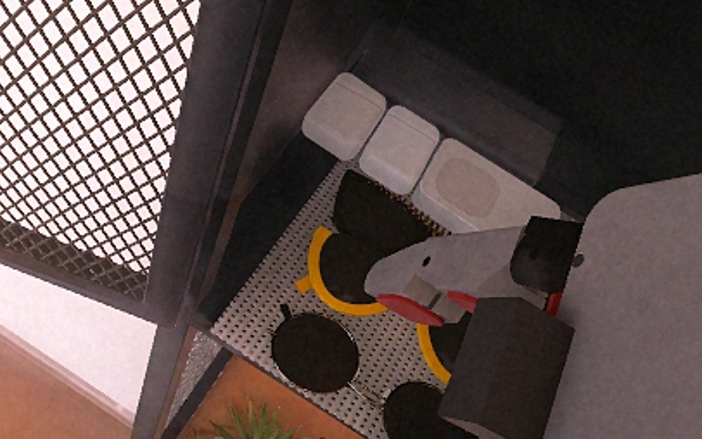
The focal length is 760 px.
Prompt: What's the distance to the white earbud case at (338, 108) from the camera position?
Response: About 529 mm.

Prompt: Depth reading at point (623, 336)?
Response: About 227 mm.

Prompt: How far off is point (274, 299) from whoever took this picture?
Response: About 453 mm.

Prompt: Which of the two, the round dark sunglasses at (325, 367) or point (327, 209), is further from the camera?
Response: Point (327, 209).

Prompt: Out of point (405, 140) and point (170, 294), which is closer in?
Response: Point (170, 294).

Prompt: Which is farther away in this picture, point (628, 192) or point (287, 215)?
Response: Point (287, 215).

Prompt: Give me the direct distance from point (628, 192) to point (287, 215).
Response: About 273 mm.

